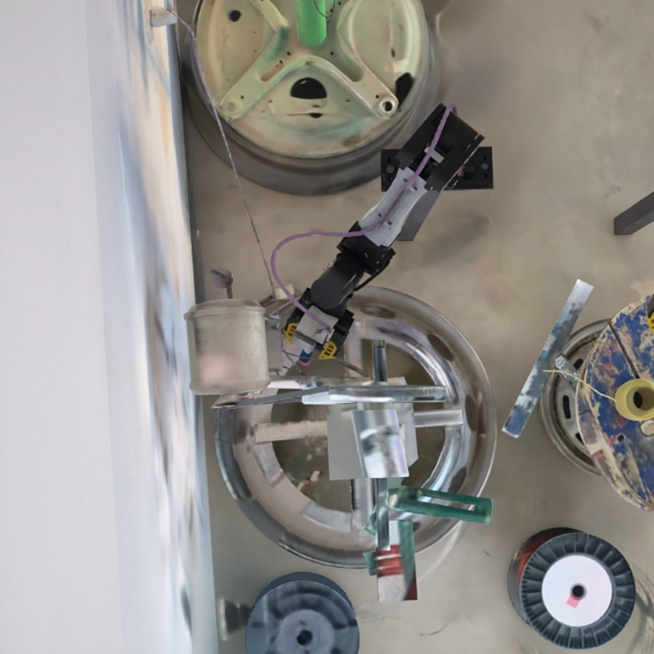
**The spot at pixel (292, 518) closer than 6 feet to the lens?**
no

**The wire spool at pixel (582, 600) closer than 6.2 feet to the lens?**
no

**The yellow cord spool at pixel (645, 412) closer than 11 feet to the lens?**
yes

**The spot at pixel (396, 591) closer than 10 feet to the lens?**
yes

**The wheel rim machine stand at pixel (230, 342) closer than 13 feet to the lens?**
yes

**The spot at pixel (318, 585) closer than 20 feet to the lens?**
yes

